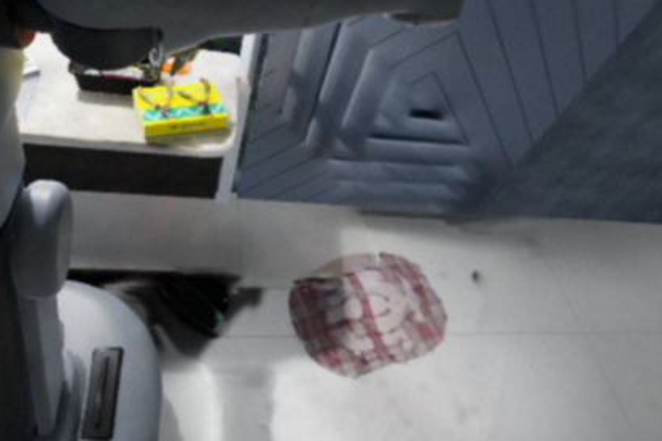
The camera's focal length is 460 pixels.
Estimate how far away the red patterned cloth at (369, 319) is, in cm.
148.0
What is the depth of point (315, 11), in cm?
45.5
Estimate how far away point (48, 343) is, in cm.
73.8
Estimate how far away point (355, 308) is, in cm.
147.6
